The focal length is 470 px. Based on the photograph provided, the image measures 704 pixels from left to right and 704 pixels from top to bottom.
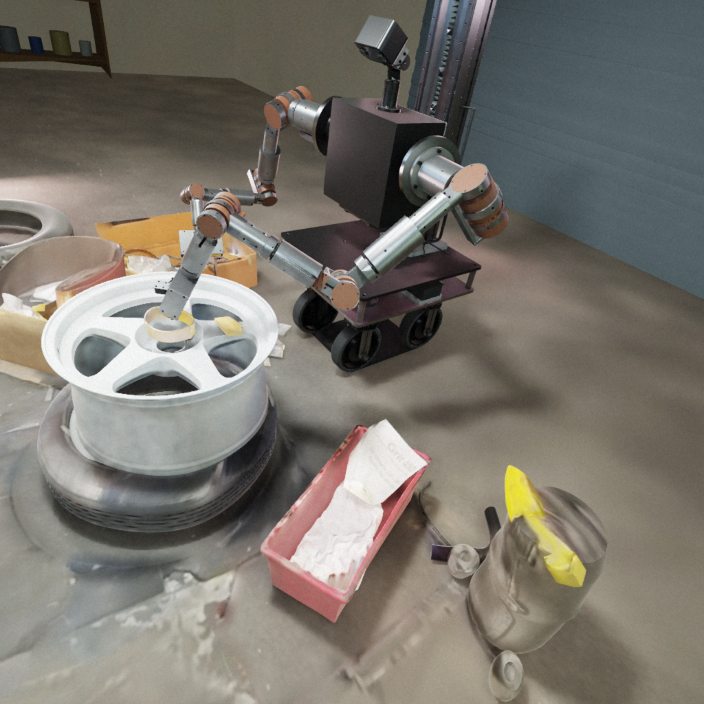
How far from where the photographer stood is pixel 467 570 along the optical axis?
1058mm

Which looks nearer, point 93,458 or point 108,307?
point 93,458

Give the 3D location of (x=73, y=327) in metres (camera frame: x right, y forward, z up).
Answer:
(-0.636, 1.066, 0.056)

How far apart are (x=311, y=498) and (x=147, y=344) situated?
1.724 feet

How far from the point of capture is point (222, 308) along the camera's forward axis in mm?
1264

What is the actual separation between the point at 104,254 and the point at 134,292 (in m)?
0.425

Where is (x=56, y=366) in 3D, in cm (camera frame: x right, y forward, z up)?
(-58.1, 91.8, -2.8)

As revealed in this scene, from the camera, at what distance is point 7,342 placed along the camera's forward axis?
4.612ft

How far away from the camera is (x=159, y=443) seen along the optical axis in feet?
3.220

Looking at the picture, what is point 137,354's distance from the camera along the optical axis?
1.009 m

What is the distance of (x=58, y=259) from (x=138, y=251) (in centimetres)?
39.1

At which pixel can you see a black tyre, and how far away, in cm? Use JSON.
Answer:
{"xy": [130, 491], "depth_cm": 99.5}

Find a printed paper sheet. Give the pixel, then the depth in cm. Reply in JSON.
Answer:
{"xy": [381, 444], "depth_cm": 118.1}

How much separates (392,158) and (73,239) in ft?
3.366

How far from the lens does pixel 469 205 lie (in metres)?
1.023

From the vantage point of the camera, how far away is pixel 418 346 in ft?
5.884

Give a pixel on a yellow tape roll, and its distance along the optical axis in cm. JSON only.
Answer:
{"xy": [183, 336], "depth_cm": 105.2}

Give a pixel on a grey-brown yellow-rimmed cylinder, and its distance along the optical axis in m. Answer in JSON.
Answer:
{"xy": [536, 565], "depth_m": 0.789}

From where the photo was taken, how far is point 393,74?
4.015 feet

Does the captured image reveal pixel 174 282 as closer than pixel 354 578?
No

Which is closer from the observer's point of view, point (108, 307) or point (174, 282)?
point (174, 282)
